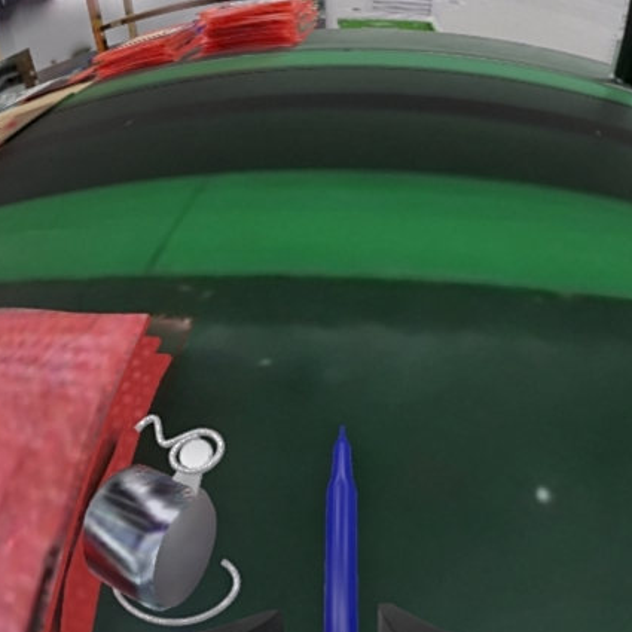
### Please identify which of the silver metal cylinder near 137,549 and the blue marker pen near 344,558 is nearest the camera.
silver metal cylinder

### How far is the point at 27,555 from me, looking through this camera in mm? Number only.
104

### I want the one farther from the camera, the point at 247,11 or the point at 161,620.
point at 247,11

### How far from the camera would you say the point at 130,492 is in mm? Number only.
108

